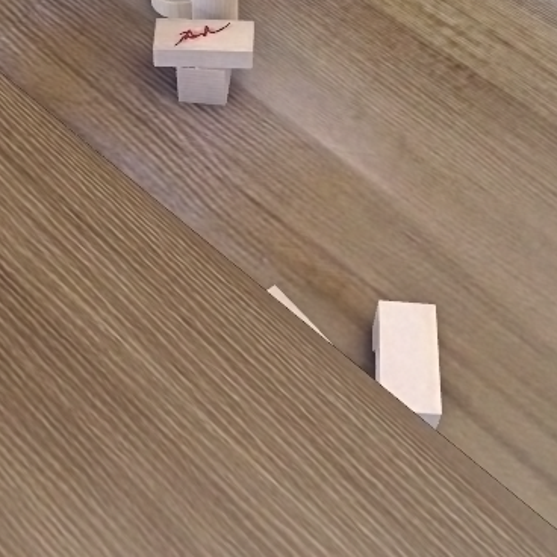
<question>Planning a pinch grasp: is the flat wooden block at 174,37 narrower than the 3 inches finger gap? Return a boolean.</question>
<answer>true</answer>
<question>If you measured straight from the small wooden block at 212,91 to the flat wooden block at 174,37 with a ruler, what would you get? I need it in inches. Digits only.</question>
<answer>1.7</answer>
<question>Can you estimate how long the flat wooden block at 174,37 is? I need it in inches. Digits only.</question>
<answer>2.3</answer>
